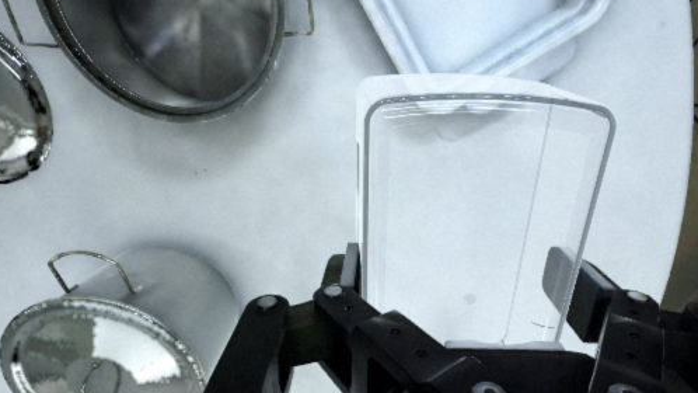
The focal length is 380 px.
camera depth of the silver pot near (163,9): 0.207 meters
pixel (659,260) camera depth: 0.224 meters
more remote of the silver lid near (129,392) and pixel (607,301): the silver lid near (129,392)
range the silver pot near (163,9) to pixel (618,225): 0.282 meters
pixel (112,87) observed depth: 0.186 meters
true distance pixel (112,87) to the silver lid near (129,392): 0.150 meters
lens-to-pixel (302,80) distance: 0.211 meters
